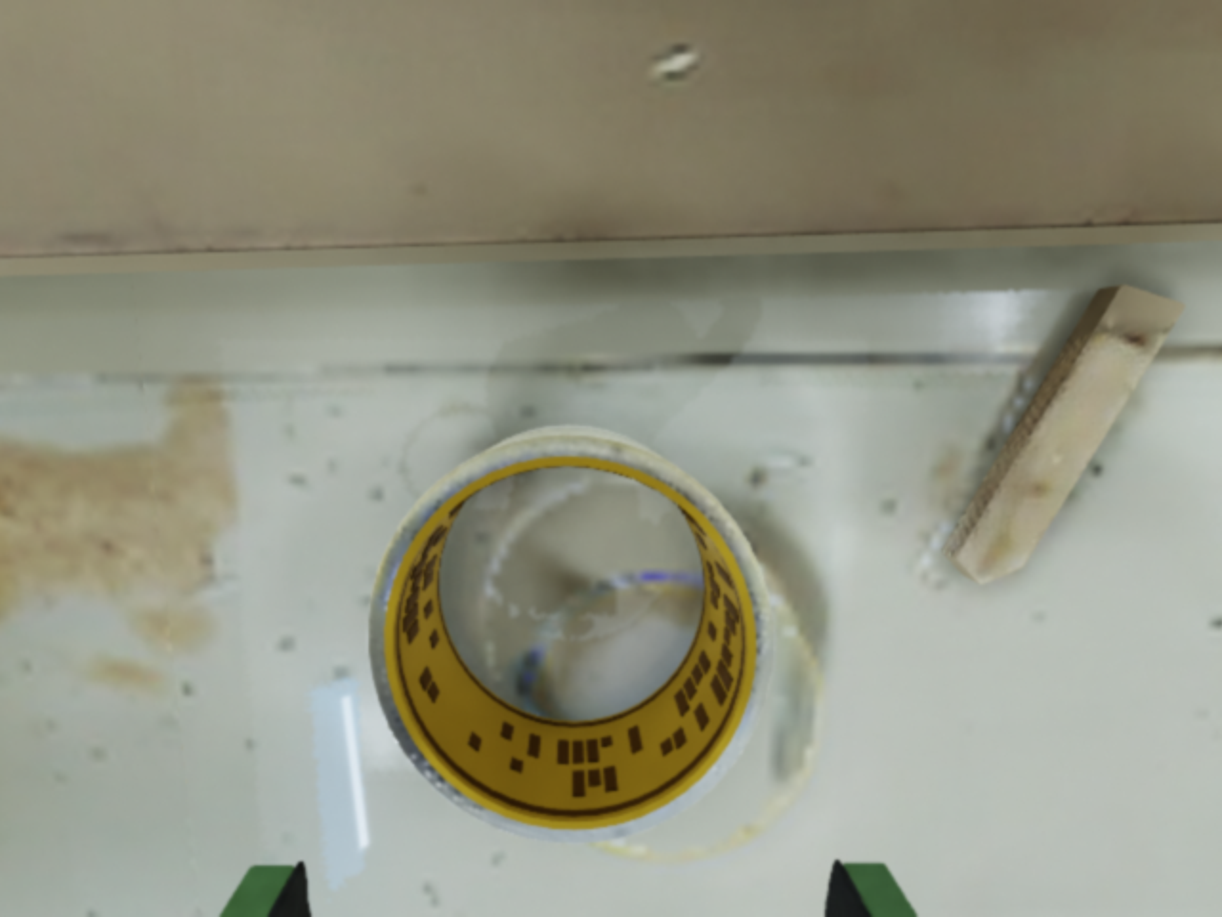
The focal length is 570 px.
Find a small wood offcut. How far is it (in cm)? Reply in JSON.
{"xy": [1074, 421], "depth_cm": 14.8}
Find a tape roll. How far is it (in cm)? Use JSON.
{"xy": [686, 717], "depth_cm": 14.1}
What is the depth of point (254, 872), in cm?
9.3
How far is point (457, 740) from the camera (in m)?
0.13
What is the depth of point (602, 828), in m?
0.12
